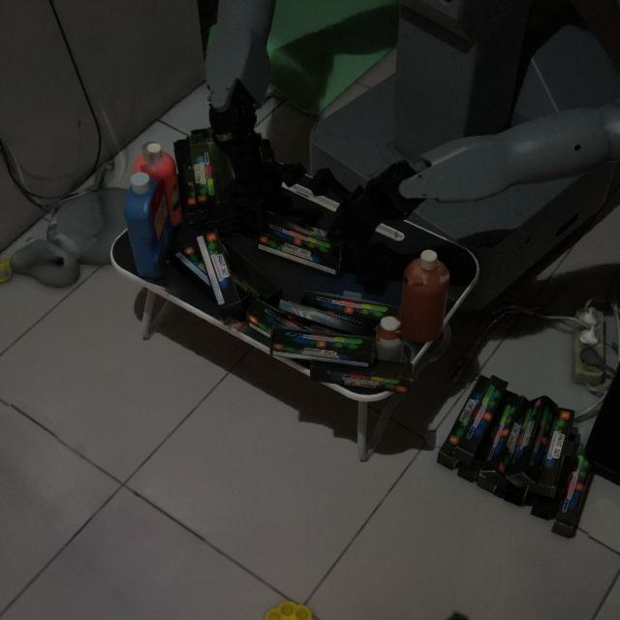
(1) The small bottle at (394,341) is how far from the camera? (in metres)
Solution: 1.7
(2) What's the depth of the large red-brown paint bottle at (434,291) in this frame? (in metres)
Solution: 1.7
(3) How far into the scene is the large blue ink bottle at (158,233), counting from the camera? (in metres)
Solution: 1.8
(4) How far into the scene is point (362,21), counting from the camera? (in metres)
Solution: 2.8
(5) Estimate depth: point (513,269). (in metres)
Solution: 2.1
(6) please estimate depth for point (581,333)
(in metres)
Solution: 2.0
